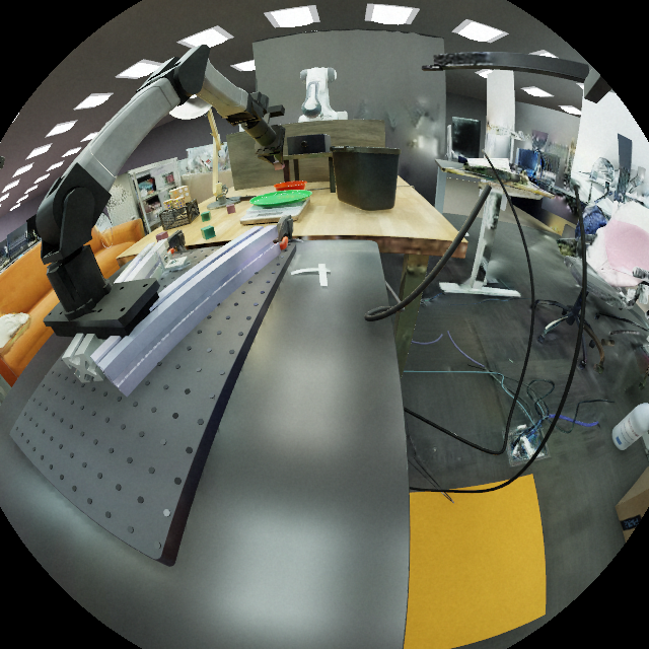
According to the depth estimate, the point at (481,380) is 1018 mm from the camera.
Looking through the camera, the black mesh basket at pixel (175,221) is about 657 mm away.
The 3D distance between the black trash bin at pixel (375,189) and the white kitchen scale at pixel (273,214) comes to 252 mm.
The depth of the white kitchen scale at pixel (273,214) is 567 mm.
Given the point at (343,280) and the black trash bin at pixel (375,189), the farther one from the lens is the black trash bin at pixel (375,189).
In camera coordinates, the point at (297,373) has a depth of 223 mm.
